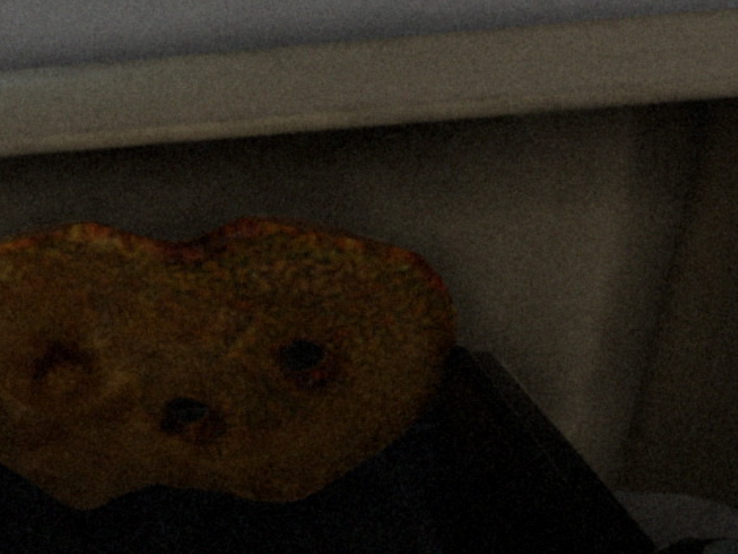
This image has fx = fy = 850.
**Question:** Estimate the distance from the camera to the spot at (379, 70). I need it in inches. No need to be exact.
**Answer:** ~3 in.

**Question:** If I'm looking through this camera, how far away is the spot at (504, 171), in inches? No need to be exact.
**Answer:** ~4 in.

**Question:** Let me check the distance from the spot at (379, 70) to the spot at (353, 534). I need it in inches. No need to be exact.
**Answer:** ~3 in.

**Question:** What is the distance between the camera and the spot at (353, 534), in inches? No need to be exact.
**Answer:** ~5 in.

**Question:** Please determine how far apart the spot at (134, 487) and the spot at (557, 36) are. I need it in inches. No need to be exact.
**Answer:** ~3 in.

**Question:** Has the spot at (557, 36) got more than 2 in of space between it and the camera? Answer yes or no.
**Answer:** Yes.

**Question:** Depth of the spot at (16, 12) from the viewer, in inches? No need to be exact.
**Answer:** ~4 in.

